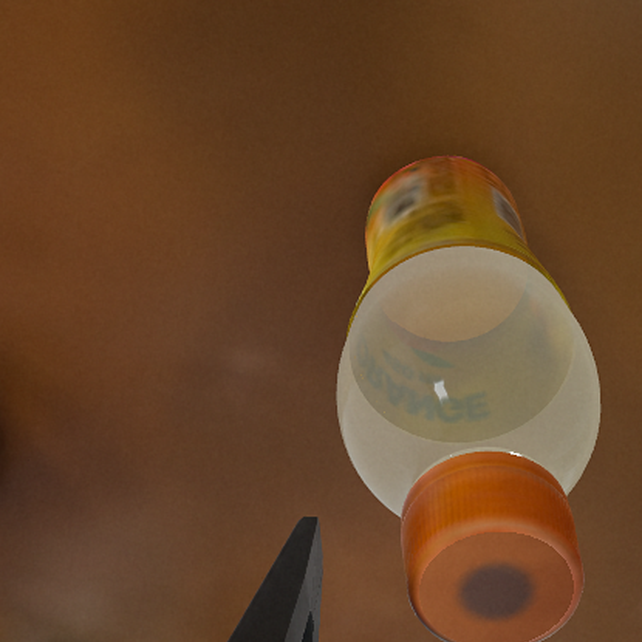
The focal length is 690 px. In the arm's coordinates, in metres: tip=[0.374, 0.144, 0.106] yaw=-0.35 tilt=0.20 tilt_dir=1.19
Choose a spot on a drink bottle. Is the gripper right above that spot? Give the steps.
Drink bottle: at (437, 361)
Spot straight below the gripper: (445, 282)
Offset right in the image ~ -0.009 m
Offset up in the image ~ 0.022 m (as if seen from straight overhead; perspective puts the point's pixel below the landing spot)
Image right, in the arm's axes = (cos(yaw), sin(yaw)) = (cos(-0.35), sin(-0.35)) = (0.939, -0.343)
Image up, in the arm's axes = (-sin(yaw), cos(yaw)) = (0.343, 0.939)
Move = offset right * image right + offset up * image up = -0.009 * (0.939, -0.343) + 0.022 * (0.343, 0.939) = (-0.001, 0.024) m
New position = tip + move = (0.374, 0.144) + (-0.001, 0.024) = (0.373, 0.168) m
Length of the move = sqrt((-0.001)**2 + 0.024**2) = 0.024 m
Lined up (within 0.02 m)? 0.024 >= 0.02, so no
